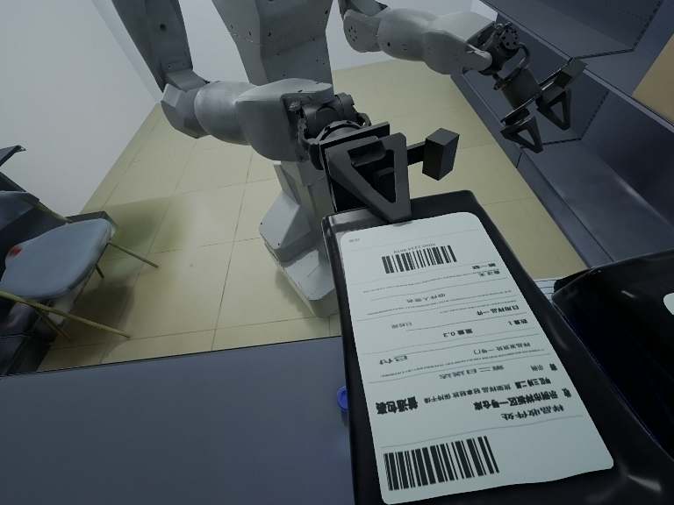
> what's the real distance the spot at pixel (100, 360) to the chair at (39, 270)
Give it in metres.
about 0.54 m
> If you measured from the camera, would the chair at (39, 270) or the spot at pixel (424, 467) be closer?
the spot at pixel (424, 467)
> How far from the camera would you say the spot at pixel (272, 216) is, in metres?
about 1.37 m
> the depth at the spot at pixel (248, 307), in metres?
about 1.54 m
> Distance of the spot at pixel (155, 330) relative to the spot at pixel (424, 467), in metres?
about 1.78 m
